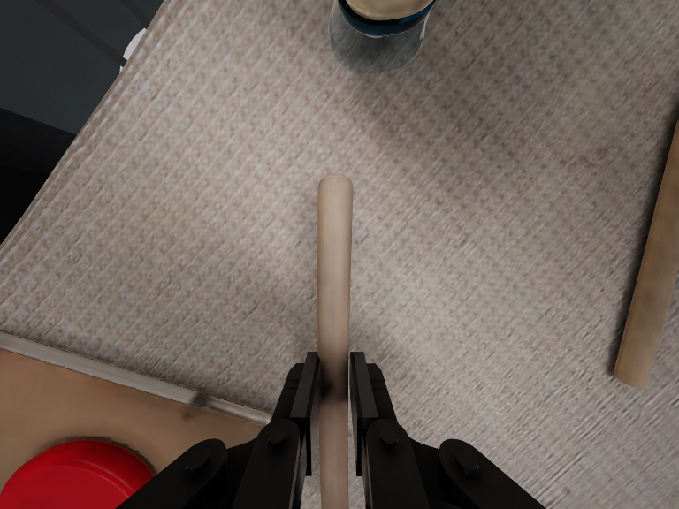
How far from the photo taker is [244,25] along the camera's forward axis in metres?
0.123

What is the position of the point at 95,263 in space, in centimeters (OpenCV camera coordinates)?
(-16.7, 0.6, 13.9)

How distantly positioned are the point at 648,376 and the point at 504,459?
0.396 feet

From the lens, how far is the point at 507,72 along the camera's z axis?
0.131 meters

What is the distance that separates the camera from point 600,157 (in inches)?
5.51

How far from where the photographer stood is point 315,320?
0.150m

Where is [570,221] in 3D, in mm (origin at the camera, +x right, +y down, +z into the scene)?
(165, -24, 145)

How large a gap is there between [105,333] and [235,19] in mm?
225

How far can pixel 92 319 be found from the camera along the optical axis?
0.474ft

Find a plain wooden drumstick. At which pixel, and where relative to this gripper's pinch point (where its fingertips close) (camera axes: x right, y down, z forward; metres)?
(333, 272), offset (-0.001, -0.051, -0.011)

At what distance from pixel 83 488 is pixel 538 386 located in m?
0.327

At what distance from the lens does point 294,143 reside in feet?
0.436

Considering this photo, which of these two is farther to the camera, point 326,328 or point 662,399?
point 662,399

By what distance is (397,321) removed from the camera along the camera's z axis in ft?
0.497

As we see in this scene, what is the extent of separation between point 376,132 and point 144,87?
0.476ft

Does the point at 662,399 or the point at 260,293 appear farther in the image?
the point at 662,399

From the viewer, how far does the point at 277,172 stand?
13.5 cm

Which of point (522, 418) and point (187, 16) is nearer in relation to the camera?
point (187, 16)
